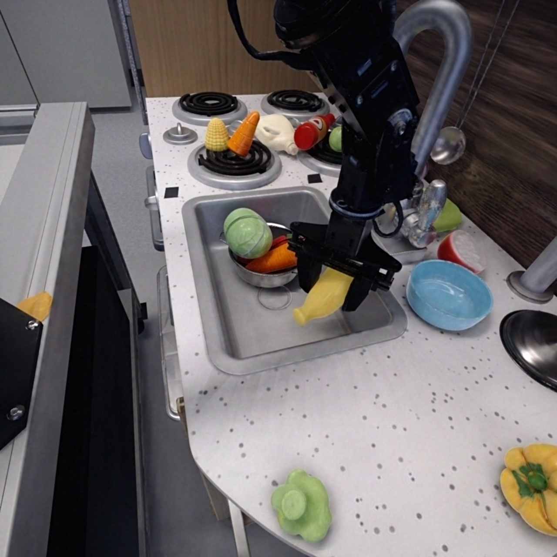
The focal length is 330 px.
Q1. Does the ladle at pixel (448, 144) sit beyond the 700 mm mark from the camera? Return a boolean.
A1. False

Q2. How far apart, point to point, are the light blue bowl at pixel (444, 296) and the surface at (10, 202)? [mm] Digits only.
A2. 454

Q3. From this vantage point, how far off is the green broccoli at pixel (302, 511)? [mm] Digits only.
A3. 174

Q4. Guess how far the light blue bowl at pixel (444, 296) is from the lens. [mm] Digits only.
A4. 343

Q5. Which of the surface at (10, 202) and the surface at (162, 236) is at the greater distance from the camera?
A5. surface at (162, 236)

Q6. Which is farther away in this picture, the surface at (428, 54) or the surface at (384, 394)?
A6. surface at (428, 54)

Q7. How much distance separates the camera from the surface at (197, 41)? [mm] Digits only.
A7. 612

